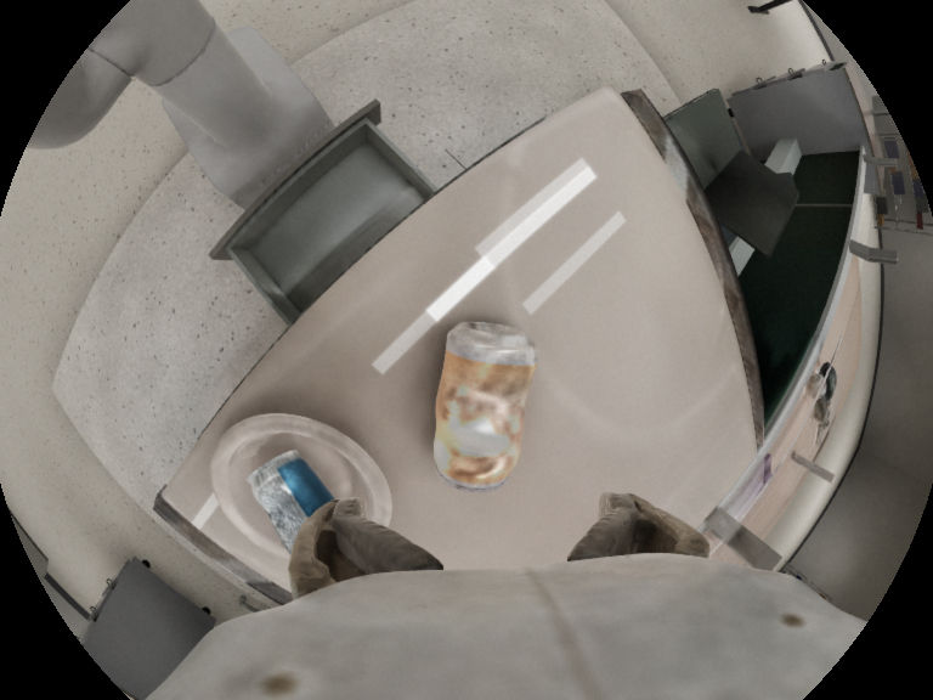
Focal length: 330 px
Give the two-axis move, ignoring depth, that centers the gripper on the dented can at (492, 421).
right by 0.009 m; up by 0.037 m

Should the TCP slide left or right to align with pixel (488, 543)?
right

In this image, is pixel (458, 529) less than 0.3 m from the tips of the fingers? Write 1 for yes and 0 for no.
1

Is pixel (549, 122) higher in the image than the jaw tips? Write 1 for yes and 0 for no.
1

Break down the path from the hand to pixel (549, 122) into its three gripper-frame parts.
right by 0.060 m; up by 0.266 m; forward by 0.053 m

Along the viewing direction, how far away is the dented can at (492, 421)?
0.205 m

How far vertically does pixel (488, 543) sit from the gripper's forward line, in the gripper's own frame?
down by 0.109 m

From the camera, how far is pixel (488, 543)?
0.306 m

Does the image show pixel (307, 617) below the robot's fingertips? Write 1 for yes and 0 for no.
1

